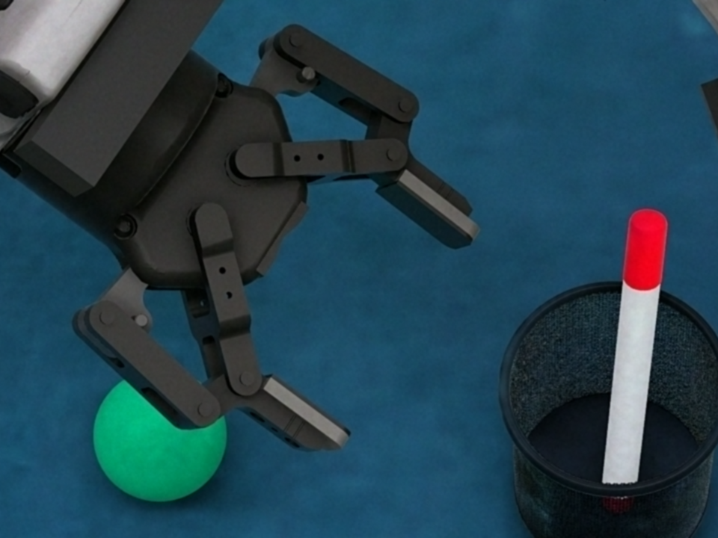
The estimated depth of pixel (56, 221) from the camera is 1101 millimetres.
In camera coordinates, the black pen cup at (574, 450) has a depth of 1030 millimetres.
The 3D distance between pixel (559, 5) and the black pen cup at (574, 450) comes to 222 millimetres.
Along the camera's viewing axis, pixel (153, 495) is 1006 millimetres out.
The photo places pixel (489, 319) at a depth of 1063 millimetres.
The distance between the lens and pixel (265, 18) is 1142 millimetres.
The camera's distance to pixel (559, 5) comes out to 1133 millimetres.
